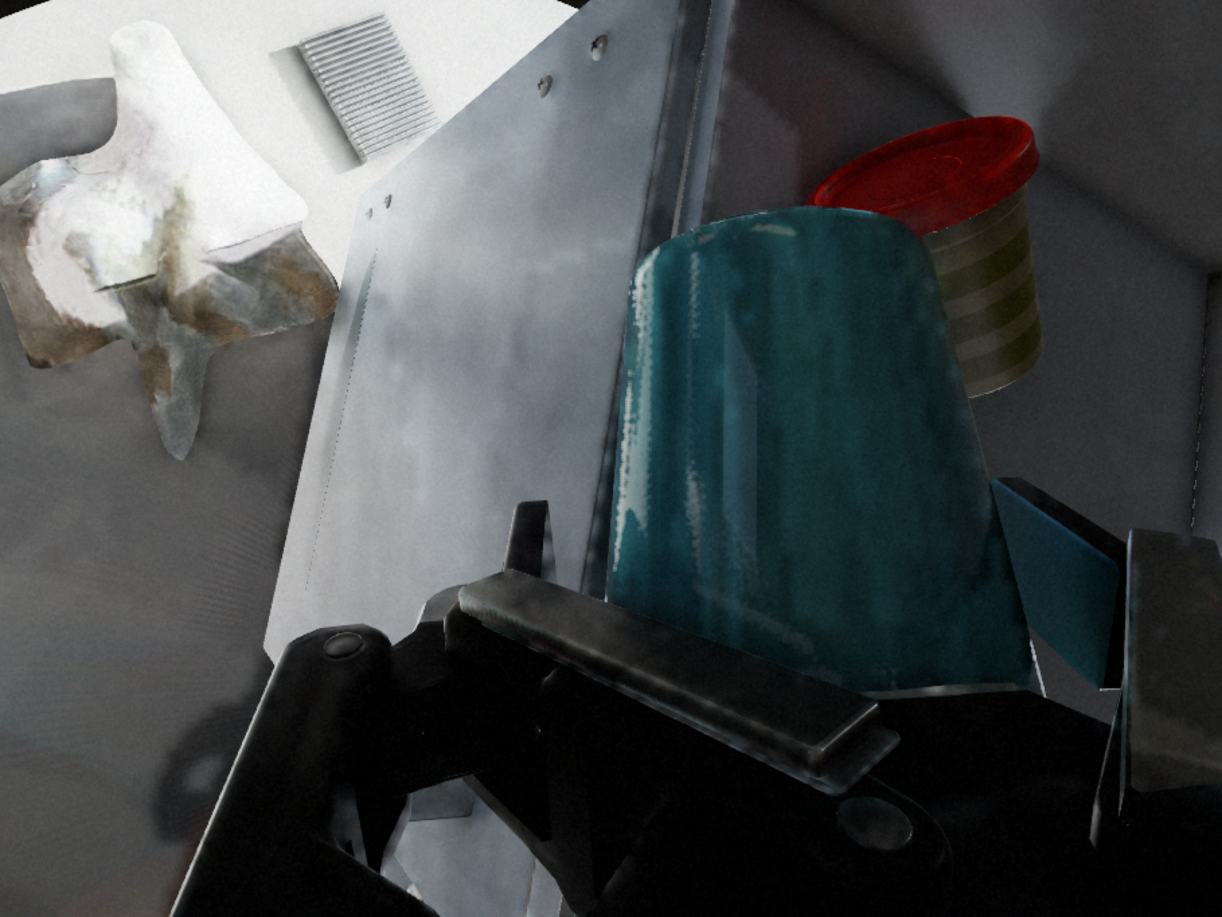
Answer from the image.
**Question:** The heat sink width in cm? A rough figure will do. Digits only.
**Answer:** 6

